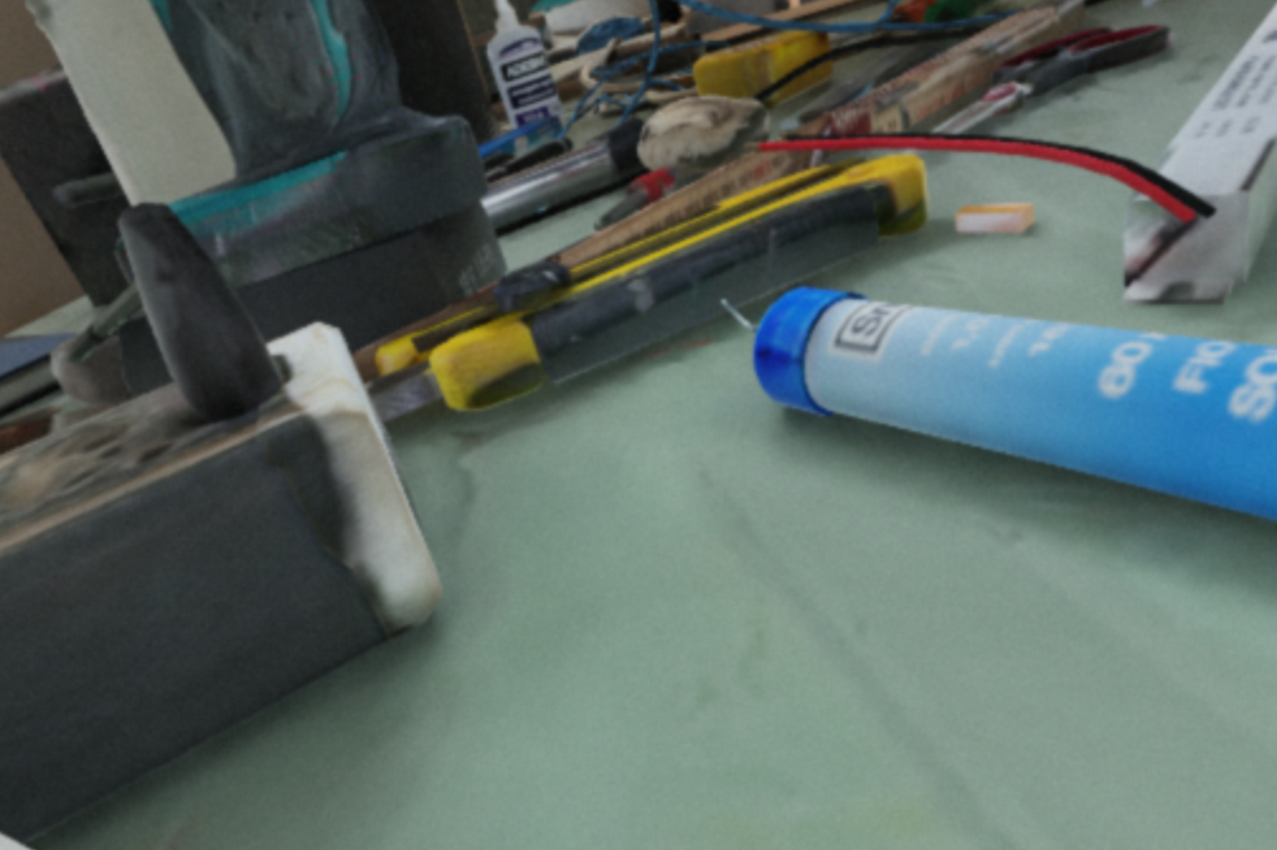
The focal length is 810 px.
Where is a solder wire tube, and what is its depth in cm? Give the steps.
Position in the image: (991, 394)
Edge pixels: (1083, 471), (1118, 329)
Size in pixels = √((1118 - 1083)² + (471 - 329)²) = 146 px
True size ≈ 1.9 cm
Depth = focal length × true size / size in pixels = 810 × 1.9 / 146 = 10.5 cm
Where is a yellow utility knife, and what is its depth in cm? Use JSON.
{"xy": [491, 369], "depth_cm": 19.4}
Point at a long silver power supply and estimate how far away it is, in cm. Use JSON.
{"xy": [1242, 138], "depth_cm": 16.3}
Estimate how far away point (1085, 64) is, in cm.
31.6
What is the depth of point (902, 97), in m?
0.329
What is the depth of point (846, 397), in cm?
13.8
